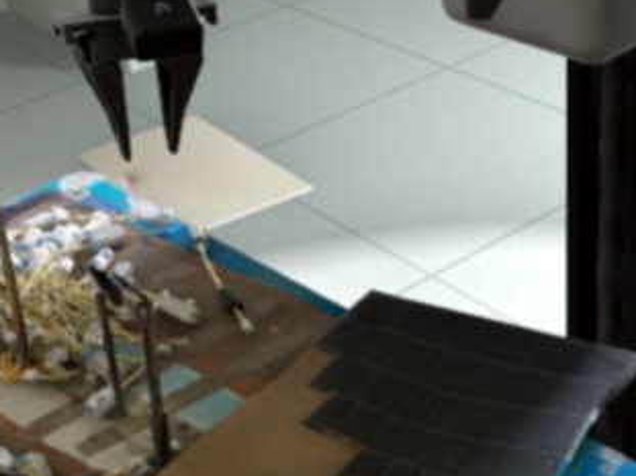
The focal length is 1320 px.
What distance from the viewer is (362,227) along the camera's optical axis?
238.2 centimetres

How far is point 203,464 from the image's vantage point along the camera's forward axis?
71.2cm

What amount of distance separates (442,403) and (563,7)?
1.114 feet

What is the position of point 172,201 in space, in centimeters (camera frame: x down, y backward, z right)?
(-7.1, -252.0, -27.9)

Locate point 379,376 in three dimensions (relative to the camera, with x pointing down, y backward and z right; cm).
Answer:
(8.3, -79.1, 3.6)

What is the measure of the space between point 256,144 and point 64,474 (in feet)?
6.568

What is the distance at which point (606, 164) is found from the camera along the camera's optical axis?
1.149 m

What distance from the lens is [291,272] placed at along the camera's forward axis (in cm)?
227.5

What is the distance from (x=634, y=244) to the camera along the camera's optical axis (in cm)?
116.1

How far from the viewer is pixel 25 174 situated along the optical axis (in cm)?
268.6

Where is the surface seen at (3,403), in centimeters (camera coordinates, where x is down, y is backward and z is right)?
(10.0, -79.5, -19.1)

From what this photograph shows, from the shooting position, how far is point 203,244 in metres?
0.949

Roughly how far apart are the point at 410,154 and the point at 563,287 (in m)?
0.551

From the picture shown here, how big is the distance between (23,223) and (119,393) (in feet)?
0.846

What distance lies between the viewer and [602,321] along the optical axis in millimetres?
1236

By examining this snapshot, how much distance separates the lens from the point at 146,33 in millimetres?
766
